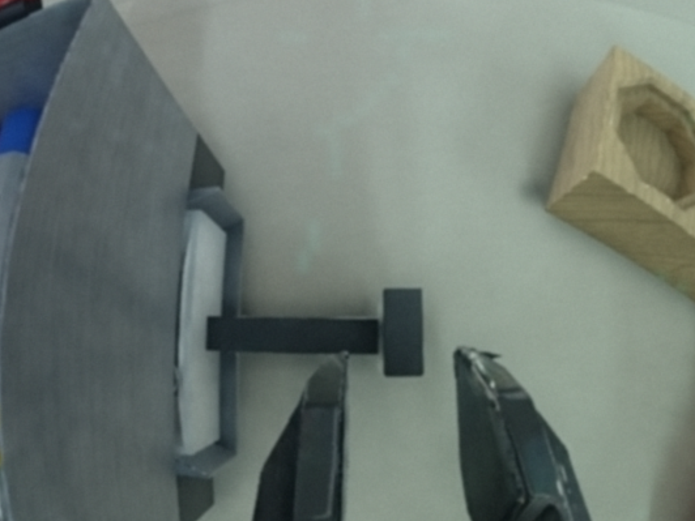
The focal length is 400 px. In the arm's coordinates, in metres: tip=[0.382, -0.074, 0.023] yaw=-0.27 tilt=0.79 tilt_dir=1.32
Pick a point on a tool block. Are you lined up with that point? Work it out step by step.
Tool block: pixel (626, 179)
Where the gripper would land, going straight down: (392, 354)
Offset right in the picture ≈ 0.081 m
Offset up in the picture ≈ 0.055 m
Picture right, in the arm's axes = (cos(yaw), sin(yaw)) = (cos(-0.27), sin(-0.27)) = (0.964, -0.267)
Picture up, in the arm's axes = (-sin(yaw), cos(yaw)) = (0.267, 0.964)
Move = offset right × picture right + offset up × picture up = 0.081 × (0.964, -0.267) + 0.055 × (0.267, 0.964) = (0.093, 0.031) m
Goal = tip + move = (0.382, -0.074) + (0.093, 0.031) = (0.475, -0.043) m
Distance to move = √(0.093² + 0.031²) = 0.098 m
Lined up (within 0.02 m)? 0.098 ≥ 0.02, so no
